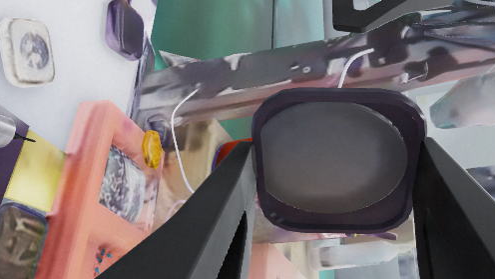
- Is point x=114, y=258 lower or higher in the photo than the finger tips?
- lower
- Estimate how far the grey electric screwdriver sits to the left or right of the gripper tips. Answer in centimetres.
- left: 17.9cm
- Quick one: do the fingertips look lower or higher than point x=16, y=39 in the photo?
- lower
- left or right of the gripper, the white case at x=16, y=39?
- left
